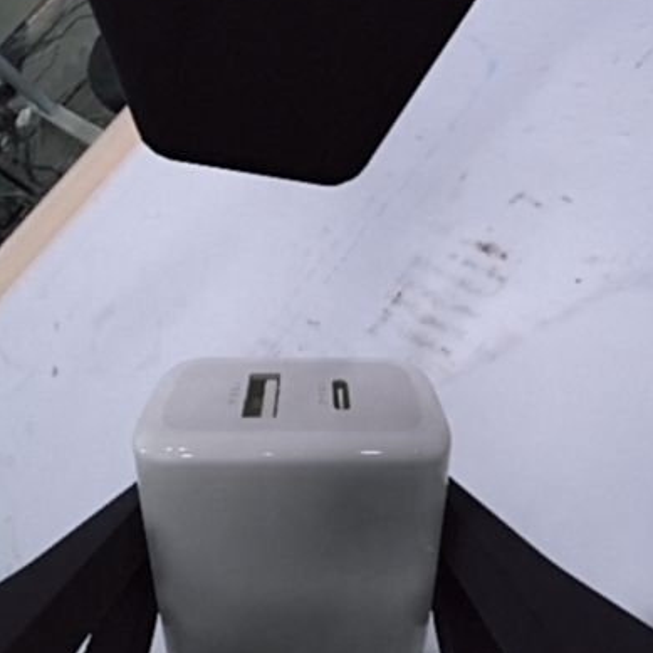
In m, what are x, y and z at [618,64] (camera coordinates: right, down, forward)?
(0.149, -0.134, 0.257)

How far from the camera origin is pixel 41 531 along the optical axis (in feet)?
0.897

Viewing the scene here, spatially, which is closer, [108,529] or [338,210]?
[108,529]

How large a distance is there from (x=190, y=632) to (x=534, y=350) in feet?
0.598

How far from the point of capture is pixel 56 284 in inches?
13.42

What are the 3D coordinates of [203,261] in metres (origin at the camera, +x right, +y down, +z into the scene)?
(-0.075, -0.040, 0.303)

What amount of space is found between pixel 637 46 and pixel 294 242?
0.669ft

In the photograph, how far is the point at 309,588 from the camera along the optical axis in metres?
0.079

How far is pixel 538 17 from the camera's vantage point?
28.4 centimetres

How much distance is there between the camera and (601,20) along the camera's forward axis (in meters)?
0.269

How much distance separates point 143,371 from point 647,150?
282mm

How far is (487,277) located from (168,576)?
0.200 metres

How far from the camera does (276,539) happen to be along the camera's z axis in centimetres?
7.5

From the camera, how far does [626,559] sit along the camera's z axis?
187mm

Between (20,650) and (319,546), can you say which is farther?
(319,546)

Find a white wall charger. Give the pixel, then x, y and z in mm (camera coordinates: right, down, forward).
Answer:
(339, 583), at (2, 39, 79)

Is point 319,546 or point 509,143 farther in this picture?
point 509,143

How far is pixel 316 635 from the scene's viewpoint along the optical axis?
0.084 m
